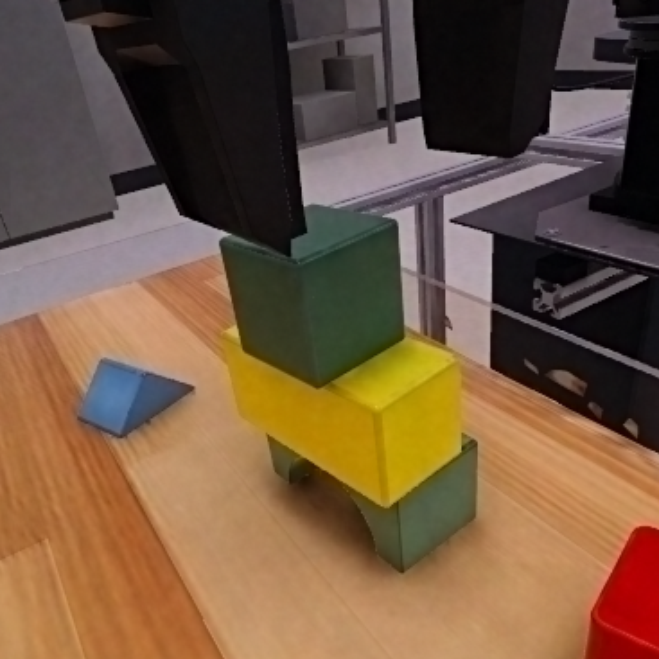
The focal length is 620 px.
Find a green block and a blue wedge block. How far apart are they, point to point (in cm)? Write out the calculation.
Green block: pixel (313, 302), depth ~ 12.5 cm
Blue wedge block: pixel (135, 403), depth ~ 23.3 cm
Offset across the image ~ 7.0 cm
Depth offset = 23.3 - 12.5 = 10.8 cm
Distance = sqrt(offset across the image**2 + depth offset**2) = sqrt(7.0**2 + 10.8**2) = 12.9 cm
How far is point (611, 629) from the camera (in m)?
0.107
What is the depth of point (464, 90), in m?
0.124
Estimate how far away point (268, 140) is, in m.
0.087
